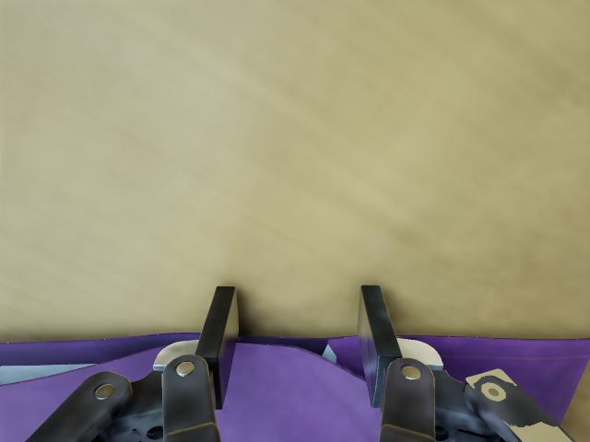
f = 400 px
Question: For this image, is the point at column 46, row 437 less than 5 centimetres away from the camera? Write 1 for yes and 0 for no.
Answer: 0

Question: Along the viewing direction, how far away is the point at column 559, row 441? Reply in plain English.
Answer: In this image, the depth of the point at column 559, row 441 is roughly 8.6 centimetres.

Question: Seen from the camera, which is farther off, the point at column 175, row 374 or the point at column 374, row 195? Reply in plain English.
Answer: Of the point at column 175, row 374 and the point at column 374, row 195, the camera is farther from the point at column 374, row 195.

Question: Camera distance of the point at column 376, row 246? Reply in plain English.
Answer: Seen from the camera, the point at column 376, row 246 lies at a depth of 14.0 centimetres.

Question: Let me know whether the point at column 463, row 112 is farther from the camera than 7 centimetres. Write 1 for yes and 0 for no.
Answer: 1

